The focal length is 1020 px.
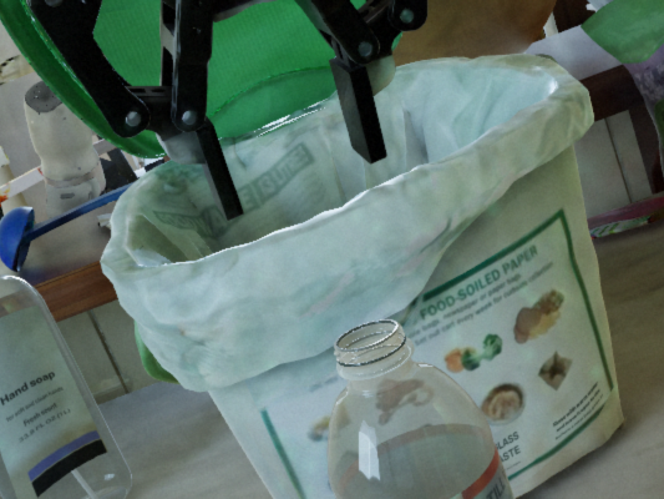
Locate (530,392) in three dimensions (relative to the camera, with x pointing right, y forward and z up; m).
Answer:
(0.109, 0.563, -0.078)

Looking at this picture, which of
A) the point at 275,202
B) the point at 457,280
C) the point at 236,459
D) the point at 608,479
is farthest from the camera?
the point at 236,459

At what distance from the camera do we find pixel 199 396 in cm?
92.0

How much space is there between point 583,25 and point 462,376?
14.33 inches

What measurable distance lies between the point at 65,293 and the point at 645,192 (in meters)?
0.56

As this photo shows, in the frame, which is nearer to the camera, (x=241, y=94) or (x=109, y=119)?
(x=109, y=119)

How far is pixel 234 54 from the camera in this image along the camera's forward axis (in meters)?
0.67

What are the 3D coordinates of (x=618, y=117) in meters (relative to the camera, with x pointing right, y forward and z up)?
(0.274, 0.980, 0.126)

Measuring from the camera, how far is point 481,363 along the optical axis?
54.7 cm

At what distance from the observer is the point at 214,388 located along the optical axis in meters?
0.52

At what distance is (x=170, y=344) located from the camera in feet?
1.70

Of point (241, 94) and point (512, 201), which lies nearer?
point (512, 201)

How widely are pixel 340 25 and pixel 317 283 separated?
170 mm

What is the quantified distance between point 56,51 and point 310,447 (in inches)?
11.42

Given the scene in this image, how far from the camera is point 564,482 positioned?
1.928 ft

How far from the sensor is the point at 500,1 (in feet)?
2.72

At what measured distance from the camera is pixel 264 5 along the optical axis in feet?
2.21
